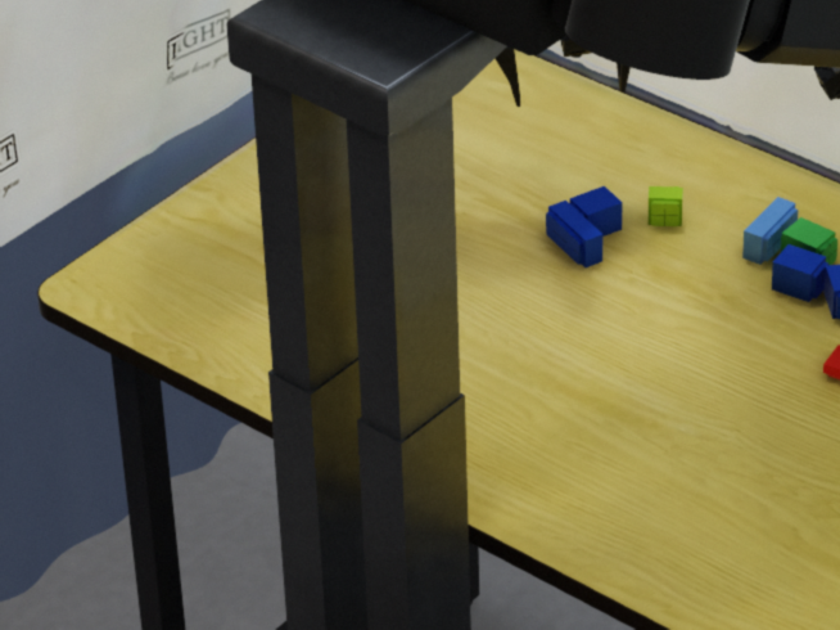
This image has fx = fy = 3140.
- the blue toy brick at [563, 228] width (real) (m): 0.04
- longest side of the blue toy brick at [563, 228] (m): 0.07
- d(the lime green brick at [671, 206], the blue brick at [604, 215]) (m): 0.06
